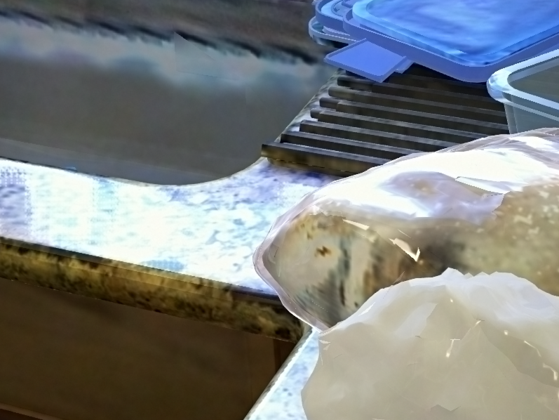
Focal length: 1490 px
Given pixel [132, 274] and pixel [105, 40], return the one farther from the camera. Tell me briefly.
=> It's pixel [105, 40].
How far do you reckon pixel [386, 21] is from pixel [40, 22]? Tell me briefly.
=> Somewhere around 479 mm.
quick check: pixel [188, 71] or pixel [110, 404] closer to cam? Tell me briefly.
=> Pixel [110, 404] is the nearer one.
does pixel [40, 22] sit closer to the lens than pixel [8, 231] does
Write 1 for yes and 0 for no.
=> 0
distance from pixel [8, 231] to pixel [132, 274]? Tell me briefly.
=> roughly 100 mm
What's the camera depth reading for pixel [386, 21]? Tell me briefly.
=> Maybe 1093 mm.
